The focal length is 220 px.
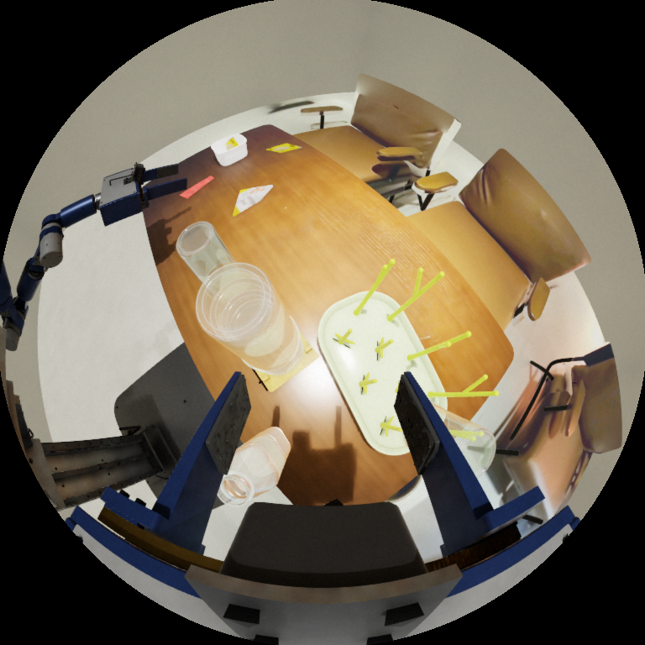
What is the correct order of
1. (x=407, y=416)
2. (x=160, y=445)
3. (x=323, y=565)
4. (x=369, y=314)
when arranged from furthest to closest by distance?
(x=160, y=445)
(x=369, y=314)
(x=407, y=416)
(x=323, y=565)

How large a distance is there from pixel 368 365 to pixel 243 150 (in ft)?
2.43

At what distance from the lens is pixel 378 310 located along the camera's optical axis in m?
0.41

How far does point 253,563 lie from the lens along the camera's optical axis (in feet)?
0.04

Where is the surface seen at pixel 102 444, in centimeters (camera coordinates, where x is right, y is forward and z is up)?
(-56.2, 31.0, -31.2)

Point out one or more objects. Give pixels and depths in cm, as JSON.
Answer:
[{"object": "white plastic bin", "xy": [228, 156], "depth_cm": 53.5}, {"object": "drying rack", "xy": [358, 338], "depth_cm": 38.6}, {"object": "yellow cup holder", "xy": [274, 380], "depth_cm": 37.9}]

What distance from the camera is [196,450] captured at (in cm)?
6.5

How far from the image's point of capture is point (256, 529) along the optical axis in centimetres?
1.9

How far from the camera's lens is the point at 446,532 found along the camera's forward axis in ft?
0.16

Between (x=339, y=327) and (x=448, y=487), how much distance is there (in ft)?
1.11

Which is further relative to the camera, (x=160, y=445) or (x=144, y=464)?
(x=160, y=445)

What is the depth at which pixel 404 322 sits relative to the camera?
39.7cm

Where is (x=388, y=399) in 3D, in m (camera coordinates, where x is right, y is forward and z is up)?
(0.112, 0.357, -0.131)

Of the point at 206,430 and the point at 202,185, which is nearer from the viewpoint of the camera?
the point at 206,430

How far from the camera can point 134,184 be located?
0.862 ft

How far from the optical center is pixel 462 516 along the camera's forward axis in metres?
0.04

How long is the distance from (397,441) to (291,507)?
1.258ft
